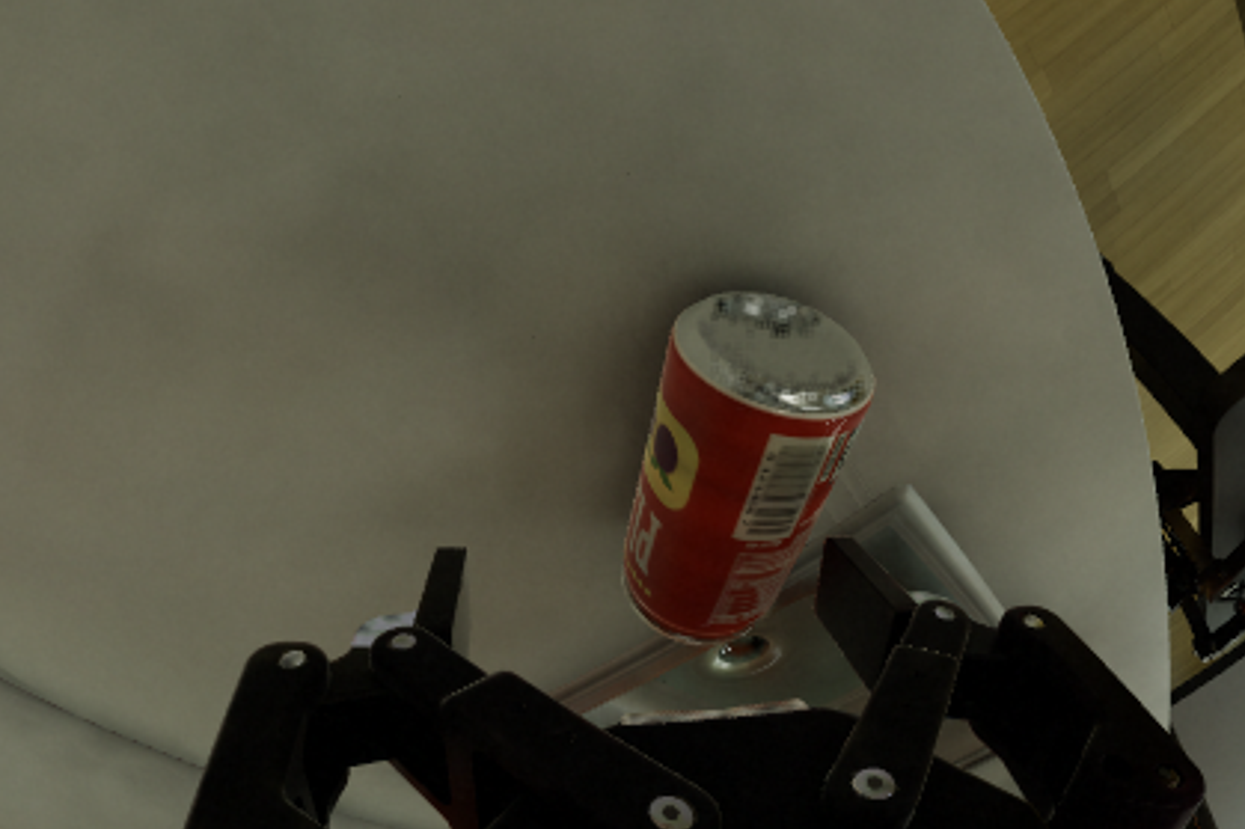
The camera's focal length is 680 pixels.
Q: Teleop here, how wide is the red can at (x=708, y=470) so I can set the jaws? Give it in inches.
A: 2.1 inches.
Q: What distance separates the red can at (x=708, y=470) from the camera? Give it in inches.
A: 6.7 inches.
